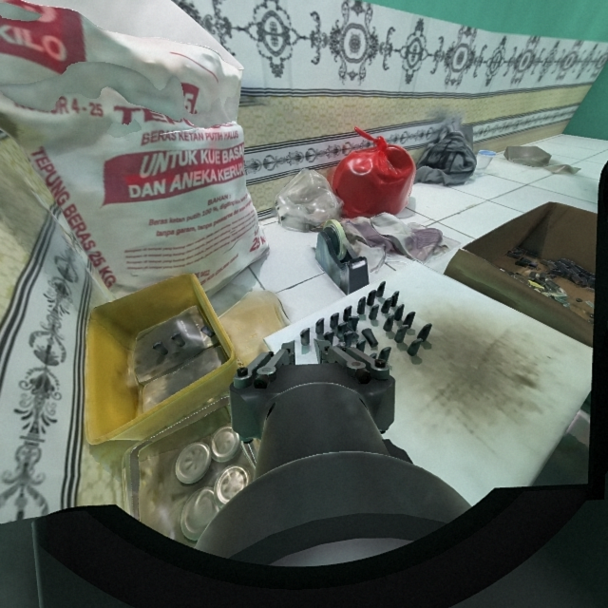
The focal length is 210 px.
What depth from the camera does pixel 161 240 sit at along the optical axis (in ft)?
1.100

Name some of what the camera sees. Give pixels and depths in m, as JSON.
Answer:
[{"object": "round disc", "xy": [191, 463], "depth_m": 0.237}, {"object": "grey cloth", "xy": [451, 169], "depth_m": 0.914}, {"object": "red plastic bag", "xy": [370, 185], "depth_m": 0.646}]

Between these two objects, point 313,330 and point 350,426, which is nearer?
point 350,426

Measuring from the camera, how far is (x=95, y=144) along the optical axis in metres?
0.268

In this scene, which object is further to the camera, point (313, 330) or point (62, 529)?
point (313, 330)

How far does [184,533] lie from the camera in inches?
7.87

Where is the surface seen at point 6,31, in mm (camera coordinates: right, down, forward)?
(-273, -249, 194)

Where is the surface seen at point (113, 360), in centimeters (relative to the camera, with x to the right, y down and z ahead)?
(-26.9, 8.0, 29.9)

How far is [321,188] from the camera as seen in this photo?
70.2 centimetres

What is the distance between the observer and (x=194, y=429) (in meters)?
0.262

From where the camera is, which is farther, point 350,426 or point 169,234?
point 169,234

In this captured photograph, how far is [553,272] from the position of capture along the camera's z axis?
502mm

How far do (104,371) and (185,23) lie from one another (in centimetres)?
61.4

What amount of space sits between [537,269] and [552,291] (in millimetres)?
88

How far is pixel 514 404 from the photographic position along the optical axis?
205 millimetres

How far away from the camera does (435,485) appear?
4.0cm

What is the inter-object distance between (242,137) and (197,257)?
0.236 m

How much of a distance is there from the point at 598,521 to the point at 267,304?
0.439 meters
